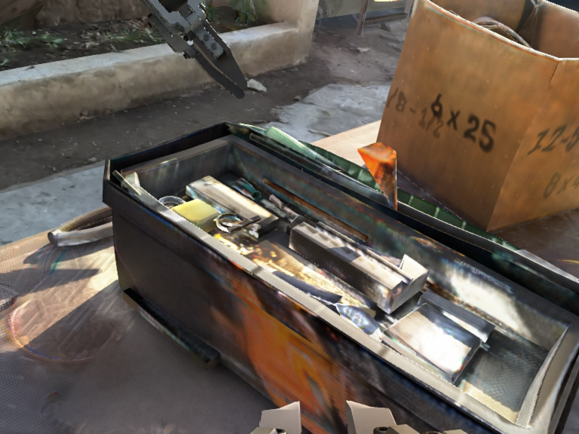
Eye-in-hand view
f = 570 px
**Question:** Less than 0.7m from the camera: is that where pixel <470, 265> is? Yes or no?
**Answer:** Yes.

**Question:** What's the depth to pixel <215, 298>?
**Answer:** 0.364m.

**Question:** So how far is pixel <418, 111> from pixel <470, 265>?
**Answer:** 0.289m.

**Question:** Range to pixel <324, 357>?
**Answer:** 0.322m.

